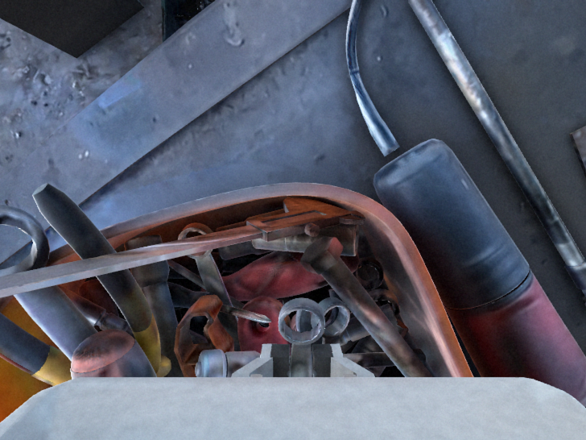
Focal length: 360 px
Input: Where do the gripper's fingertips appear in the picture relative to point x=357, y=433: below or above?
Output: above
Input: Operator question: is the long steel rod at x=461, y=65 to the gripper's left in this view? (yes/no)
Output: no
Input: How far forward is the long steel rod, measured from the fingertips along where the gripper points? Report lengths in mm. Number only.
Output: 83
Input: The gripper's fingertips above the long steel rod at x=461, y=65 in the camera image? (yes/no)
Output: no
